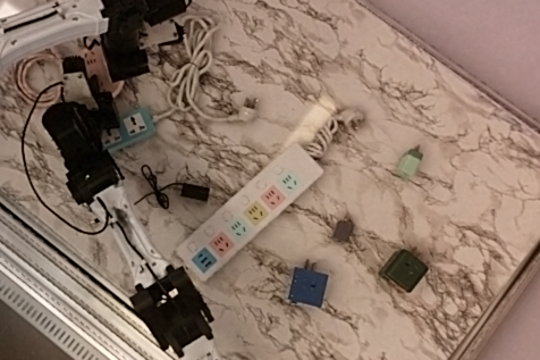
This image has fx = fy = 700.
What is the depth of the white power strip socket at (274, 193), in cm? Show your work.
True size ≈ 7.8 cm
Endpoints: (257, 175), (286, 207)
Size in the image = √((286 − 257)² + (207 − 175)²) = 43 px
Distance = focal length × true size ÷ size in the image = 700 × 7.8 ÷ 43 = 127.0 cm
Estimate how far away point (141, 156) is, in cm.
130.4
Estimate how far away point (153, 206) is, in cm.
129.1
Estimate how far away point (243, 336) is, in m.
1.25
